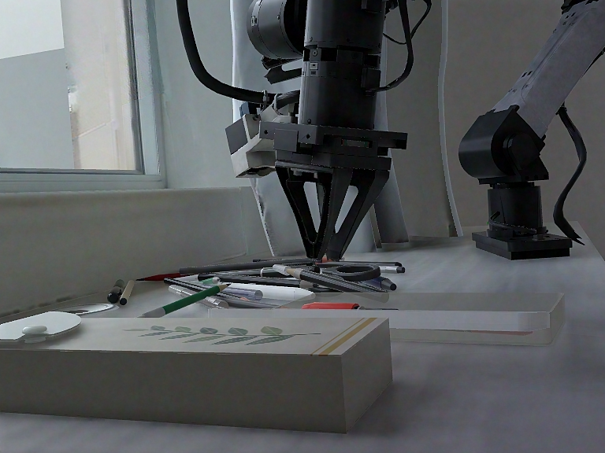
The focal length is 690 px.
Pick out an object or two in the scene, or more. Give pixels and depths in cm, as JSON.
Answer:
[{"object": "green pencil", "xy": [173, 307], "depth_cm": 52.2}, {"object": "beige pencil case", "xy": [235, 388], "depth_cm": 25.9}]

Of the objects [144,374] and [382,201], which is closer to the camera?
[144,374]

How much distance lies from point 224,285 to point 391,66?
69.5cm

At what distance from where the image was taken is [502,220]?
81.2cm

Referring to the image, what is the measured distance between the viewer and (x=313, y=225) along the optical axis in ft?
1.703

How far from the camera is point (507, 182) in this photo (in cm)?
81.9

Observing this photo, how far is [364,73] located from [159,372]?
286 millimetres

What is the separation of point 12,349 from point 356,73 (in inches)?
11.59

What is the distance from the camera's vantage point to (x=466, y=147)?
830 millimetres

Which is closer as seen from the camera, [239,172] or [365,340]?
[365,340]

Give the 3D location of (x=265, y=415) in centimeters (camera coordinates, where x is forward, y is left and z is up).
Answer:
(25.5, 1.4, -7.0)

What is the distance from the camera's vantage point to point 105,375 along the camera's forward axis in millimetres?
280

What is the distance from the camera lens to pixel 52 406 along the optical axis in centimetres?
29.1

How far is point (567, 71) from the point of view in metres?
0.831

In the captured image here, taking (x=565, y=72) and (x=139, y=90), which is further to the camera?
(x=139, y=90)

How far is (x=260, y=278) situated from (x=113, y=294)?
0.428 feet

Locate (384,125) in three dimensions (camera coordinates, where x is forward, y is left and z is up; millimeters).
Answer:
(1038, -123, 153)

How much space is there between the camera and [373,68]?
1.606ft
